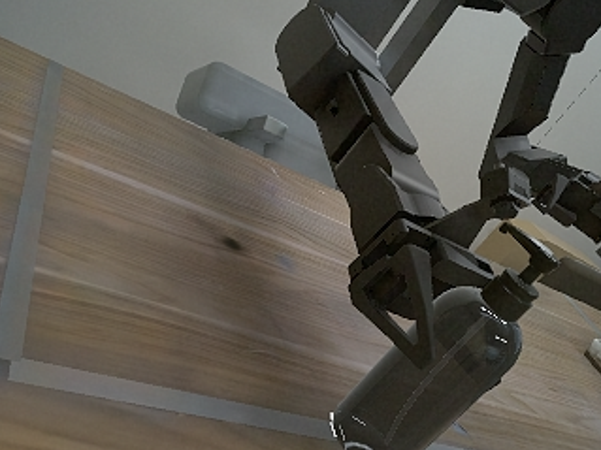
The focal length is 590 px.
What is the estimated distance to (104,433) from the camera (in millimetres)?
340

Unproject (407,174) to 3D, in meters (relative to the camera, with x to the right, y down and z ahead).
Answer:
(0.093, -0.044, 0.516)

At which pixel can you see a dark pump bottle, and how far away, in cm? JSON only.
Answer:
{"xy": [387, 405], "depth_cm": 41.1}

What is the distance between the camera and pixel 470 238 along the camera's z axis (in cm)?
46.3

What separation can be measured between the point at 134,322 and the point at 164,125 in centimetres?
37.6

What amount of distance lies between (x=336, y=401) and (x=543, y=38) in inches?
34.81

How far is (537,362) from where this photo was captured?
0.84 metres

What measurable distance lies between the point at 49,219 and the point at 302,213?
0.37 meters

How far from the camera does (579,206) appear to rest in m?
0.99

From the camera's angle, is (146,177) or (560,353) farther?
(560,353)

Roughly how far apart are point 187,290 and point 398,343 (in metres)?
0.19

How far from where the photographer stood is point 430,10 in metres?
1.14

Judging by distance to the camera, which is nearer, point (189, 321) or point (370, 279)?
point (370, 279)

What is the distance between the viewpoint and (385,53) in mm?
1218

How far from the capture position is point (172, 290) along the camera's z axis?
483 millimetres

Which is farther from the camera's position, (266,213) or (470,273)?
(266,213)

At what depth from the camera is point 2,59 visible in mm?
628

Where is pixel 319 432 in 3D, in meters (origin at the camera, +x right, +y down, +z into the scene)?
(0.014, 0.158, 0.453)
